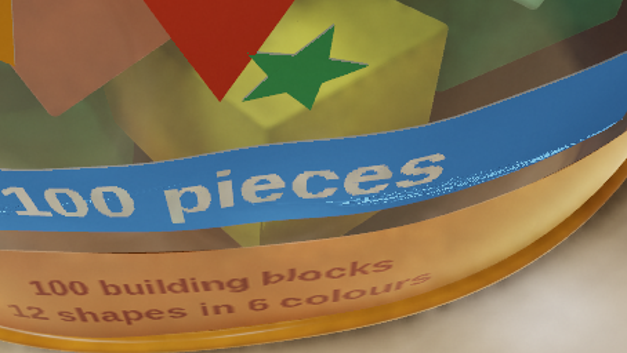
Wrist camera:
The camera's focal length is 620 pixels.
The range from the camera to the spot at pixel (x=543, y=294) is 13.8 cm.
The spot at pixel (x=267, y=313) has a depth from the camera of 12.5 cm.
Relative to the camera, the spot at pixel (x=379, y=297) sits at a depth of 12.7 cm.
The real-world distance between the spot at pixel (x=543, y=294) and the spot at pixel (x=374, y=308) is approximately 3.4 cm.
